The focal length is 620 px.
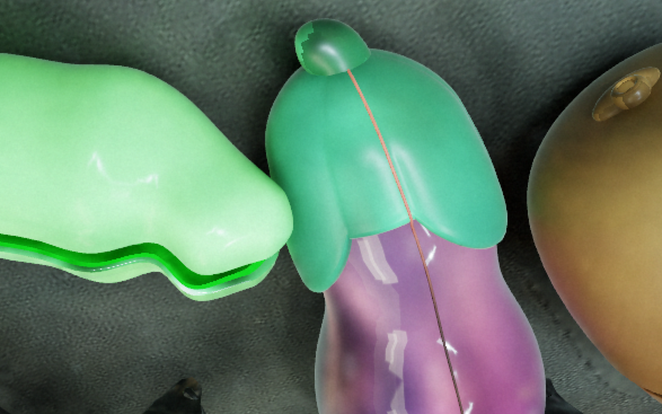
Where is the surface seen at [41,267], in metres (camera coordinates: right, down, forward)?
(-0.053, 0.011, 0.114)

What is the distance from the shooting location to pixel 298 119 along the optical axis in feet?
0.243

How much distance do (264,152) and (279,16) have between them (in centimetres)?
2.2

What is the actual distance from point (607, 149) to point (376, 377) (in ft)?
0.137

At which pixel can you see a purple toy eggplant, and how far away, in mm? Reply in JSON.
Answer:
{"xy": [405, 170], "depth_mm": 72}

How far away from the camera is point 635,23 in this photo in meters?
0.089

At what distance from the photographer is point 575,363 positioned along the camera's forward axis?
0.423ft

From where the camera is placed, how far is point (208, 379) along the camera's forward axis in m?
0.131

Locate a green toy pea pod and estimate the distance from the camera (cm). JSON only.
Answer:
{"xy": [148, 143], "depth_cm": 7.2}

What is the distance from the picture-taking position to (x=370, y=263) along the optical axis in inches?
3.04

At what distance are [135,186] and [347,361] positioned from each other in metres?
0.039

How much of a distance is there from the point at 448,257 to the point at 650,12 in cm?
4.7

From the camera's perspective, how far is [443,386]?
8.4 centimetres

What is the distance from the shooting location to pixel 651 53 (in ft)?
0.253

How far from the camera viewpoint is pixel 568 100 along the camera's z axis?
0.096m

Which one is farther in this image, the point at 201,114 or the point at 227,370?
the point at 227,370

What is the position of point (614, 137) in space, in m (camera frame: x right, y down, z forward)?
(0.032, -0.008, 0.070)

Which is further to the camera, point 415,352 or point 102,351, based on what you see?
point 102,351

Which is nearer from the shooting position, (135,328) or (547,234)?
(547,234)
